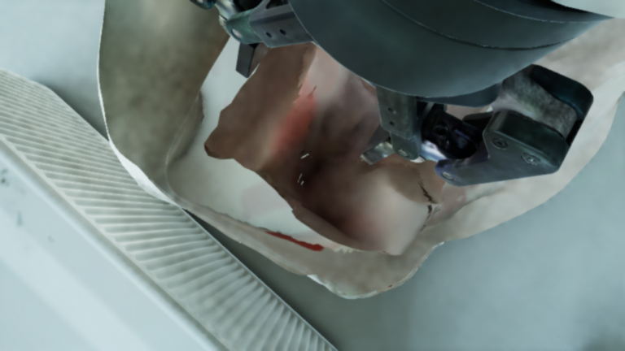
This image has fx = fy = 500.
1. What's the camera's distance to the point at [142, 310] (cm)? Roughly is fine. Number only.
20
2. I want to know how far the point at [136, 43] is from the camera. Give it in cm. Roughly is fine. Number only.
22
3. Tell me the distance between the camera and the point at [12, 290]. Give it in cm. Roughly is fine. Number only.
21
